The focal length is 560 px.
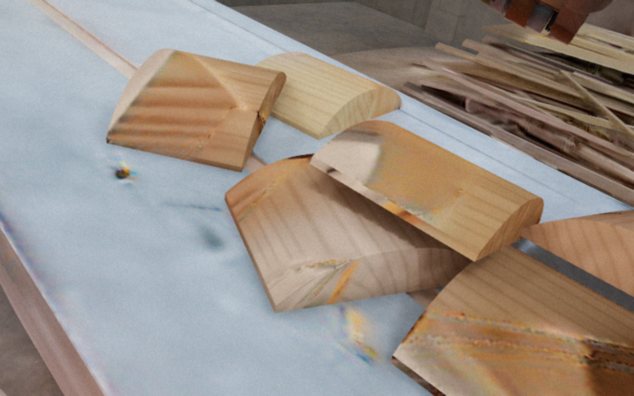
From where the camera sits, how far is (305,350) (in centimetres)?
24.4

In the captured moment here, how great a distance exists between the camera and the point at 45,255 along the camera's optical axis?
0.271 metres

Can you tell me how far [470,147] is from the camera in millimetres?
459

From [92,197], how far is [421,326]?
195mm

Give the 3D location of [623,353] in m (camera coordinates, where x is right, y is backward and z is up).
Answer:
(0.125, -0.229, -0.064)

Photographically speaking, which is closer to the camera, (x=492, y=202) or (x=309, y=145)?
(x=492, y=202)

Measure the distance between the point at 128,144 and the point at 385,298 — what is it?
20.0cm

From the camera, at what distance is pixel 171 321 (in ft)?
0.809

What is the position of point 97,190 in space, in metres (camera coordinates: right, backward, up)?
(-0.127, -0.324, 0.005)

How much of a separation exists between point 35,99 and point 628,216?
1.313 feet

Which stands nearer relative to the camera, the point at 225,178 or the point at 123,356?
the point at 123,356

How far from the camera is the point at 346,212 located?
291mm

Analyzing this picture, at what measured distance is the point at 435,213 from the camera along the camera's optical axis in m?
0.263

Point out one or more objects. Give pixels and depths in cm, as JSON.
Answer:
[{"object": "wooden block", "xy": [572, 242], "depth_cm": 28.9}]

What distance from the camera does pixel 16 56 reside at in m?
0.476

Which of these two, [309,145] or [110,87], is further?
[110,87]

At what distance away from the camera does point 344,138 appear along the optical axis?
300 mm

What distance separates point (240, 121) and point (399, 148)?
0.122m
